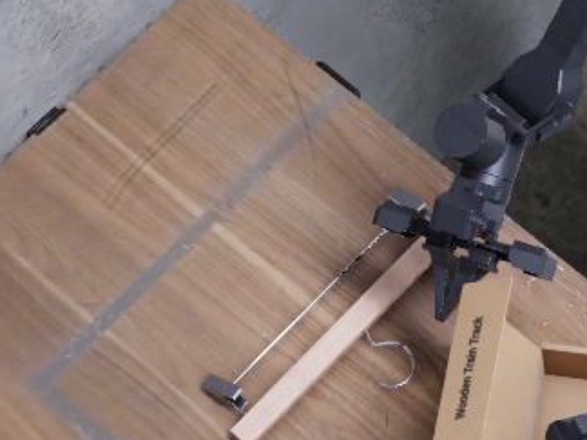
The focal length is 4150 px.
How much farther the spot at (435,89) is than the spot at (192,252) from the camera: 0.85m.
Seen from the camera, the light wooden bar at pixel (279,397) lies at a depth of 4.35m.
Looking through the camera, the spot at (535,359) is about 4.28m away.
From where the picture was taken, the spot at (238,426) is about 4.34m away.
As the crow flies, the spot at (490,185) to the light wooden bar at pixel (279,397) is 0.34m.
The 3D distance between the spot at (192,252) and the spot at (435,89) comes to 0.92m.
